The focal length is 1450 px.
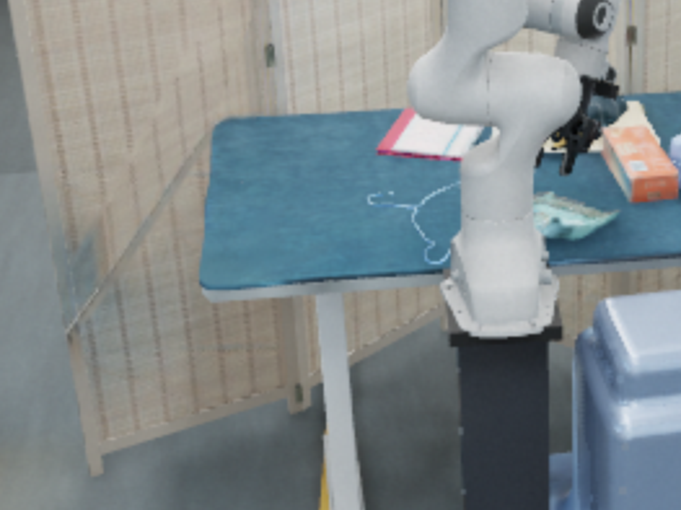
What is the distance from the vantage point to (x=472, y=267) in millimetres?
2168

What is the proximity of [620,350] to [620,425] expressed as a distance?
0.109 meters

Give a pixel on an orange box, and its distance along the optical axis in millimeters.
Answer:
(643, 159), 2579 millimeters

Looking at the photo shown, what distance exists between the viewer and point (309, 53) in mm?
3061

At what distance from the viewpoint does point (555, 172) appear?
2.680m

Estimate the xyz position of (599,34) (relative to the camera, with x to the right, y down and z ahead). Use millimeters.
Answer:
(418, -357, 2313)

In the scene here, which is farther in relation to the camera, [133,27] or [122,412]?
[122,412]

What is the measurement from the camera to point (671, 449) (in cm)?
203.7

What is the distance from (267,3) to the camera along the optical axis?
9.643 feet

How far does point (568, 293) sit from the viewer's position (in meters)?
3.392

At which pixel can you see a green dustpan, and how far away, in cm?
(573,223), 240.7 cm

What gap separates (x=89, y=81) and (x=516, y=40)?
3.066 ft

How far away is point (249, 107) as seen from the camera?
3.025 m

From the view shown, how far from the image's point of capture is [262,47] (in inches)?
117.13

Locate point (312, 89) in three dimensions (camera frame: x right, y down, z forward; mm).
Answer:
(-60, -352, 3101)

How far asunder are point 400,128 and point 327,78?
0.994 ft

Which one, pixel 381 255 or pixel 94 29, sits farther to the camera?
pixel 94 29

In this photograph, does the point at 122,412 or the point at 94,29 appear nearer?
the point at 94,29

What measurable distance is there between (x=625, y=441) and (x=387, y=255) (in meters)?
0.583
